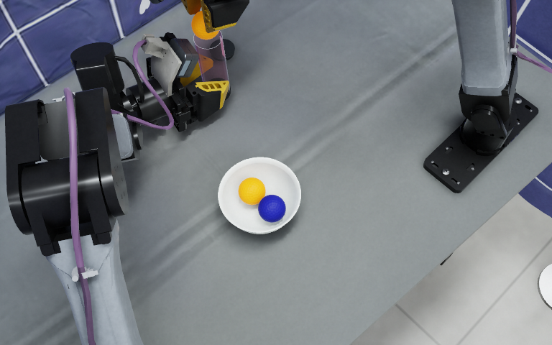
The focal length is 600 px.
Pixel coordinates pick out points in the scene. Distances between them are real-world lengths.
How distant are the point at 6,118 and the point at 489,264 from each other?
4.419 feet

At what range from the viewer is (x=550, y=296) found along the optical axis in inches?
60.37

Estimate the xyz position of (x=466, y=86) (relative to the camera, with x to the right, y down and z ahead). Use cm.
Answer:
(24.3, -11.0, 77.2)

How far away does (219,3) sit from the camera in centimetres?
73.5

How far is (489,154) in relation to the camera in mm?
883

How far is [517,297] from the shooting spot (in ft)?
5.073

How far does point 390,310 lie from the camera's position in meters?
1.537

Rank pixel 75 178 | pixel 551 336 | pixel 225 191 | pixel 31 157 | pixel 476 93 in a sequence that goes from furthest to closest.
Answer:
pixel 551 336 → pixel 225 191 → pixel 476 93 → pixel 31 157 → pixel 75 178

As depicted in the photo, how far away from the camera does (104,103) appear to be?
557mm

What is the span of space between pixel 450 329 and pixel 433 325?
4.3 cm

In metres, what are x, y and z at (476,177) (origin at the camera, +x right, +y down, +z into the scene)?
(0.292, 0.007, 0.881)

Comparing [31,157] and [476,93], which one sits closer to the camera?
[31,157]

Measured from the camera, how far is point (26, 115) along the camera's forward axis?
0.550 metres

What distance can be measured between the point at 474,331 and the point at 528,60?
0.912 metres

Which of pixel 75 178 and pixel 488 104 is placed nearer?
pixel 75 178

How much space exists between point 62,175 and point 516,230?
139.5 centimetres

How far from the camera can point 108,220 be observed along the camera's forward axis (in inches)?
20.91
